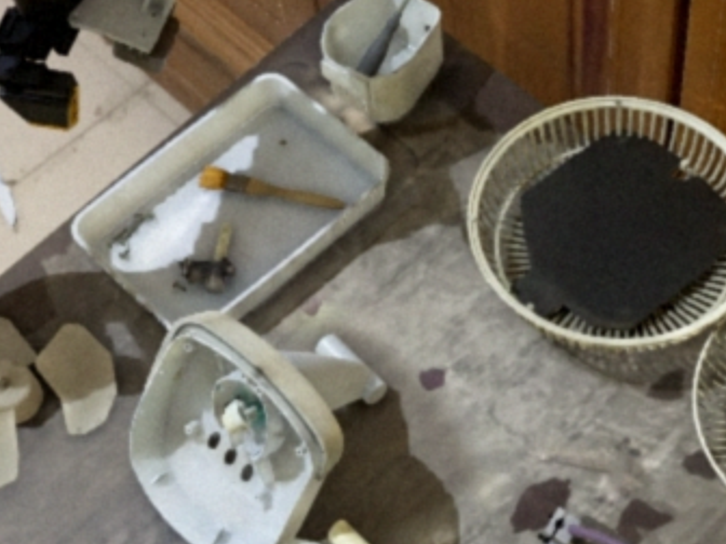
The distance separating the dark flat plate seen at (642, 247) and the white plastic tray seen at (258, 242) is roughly 0.34 metres.
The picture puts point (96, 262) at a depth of 1.41 metres.
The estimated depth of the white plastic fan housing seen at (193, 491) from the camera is 1.27 metres.
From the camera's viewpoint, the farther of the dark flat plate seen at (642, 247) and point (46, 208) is point (46, 208).
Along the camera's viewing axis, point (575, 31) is 1.49 metres out.
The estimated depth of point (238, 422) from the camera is 1.18 metres.
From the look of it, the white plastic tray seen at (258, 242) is 1.40 metres from the camera.
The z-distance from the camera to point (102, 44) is 2.62 metres.
